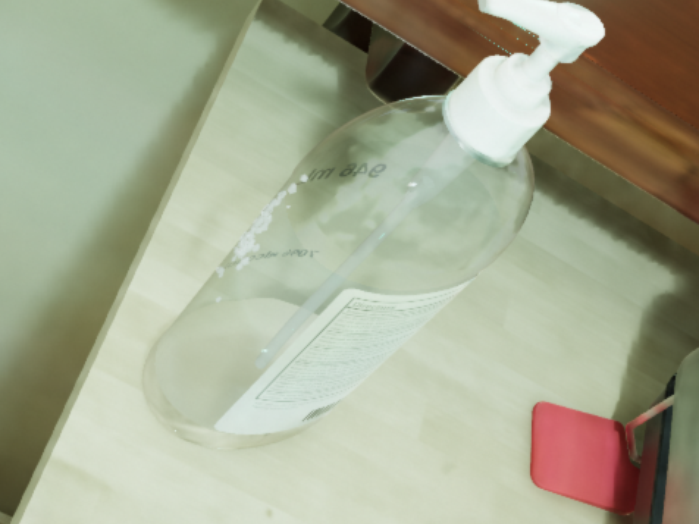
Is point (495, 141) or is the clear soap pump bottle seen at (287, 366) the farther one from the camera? I'd go with the clear soap pump bottle seen at (287, 366).
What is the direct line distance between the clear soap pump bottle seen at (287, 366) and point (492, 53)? Best guess: 7.1 in.
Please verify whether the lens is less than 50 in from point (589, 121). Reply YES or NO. YES.
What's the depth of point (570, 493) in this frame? Around 27.0 in.
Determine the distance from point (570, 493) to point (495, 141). It's about 11.2 in.
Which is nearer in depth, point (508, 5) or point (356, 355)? Point (508, 5), I think.
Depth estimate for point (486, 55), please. Roughly 24.2 in from the viewpoint.
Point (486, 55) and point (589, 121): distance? 2.3 in or so.
